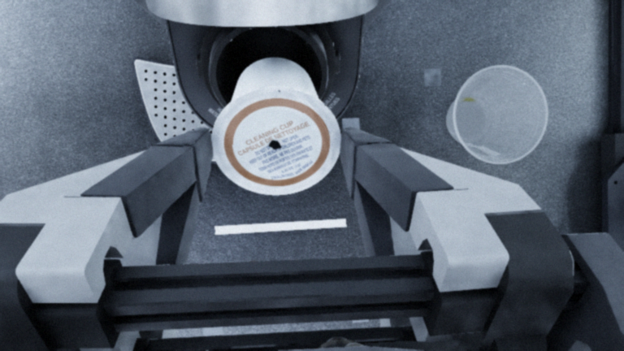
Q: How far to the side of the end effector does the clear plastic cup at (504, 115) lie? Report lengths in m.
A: right: 0.246 m
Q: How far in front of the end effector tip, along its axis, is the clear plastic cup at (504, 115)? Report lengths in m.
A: ~0.252 m
